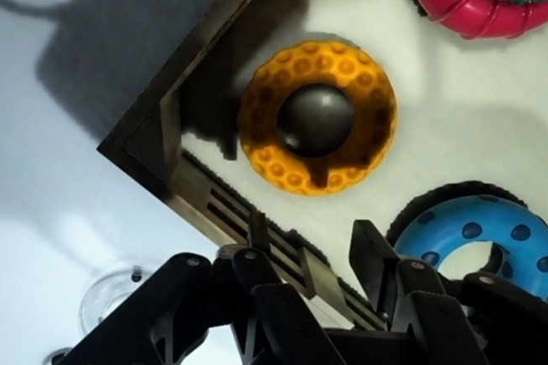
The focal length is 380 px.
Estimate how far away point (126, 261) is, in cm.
26.3
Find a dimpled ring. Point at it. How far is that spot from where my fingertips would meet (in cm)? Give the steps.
Where the fingertips would meet: pixel (306, 233), depth ≈ 17.0 cm
Dimpled ring: pixel (329, 60), depth ≈ 19.3 cm
Forward = object depth - fingertip depth = 19.3 - 17.0 = 2.3 cm
Right of the fingertips ≈ 1.7 cm
Down from the fingertips ≈ -8.4 cm
Distance = √(forward² + right² + down²) = √(2.3² + 1.7² + (-8.4)²) = 8.9 cm
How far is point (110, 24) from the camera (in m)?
0.215
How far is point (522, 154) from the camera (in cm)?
22.6
